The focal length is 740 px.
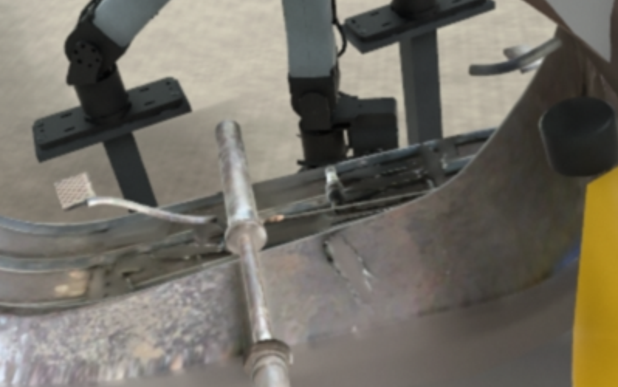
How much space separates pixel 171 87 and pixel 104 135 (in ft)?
0.375

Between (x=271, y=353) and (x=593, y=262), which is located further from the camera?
(x=271, y=353)

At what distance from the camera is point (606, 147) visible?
0.389 m

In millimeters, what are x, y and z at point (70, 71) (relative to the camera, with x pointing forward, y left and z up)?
(899, 296, 151)

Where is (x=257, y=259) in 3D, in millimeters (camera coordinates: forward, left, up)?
(616, 43, -54)

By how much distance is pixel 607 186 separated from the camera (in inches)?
15.62

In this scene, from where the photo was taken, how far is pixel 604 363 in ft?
1.269

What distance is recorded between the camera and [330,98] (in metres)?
0.896

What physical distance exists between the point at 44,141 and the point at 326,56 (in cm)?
38.2

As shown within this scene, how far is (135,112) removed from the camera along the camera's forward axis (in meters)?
0.963

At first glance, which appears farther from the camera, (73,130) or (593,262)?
(73,130)

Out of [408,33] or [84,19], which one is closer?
[84,19]

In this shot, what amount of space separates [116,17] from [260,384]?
52.3 centimetres

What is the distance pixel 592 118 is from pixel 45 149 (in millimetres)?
736

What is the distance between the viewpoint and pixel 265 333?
549mm

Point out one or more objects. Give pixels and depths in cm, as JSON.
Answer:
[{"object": "pedal", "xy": [73, 186], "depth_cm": 65.9}]

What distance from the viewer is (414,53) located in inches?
42.87

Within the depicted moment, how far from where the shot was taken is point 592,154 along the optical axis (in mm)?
389
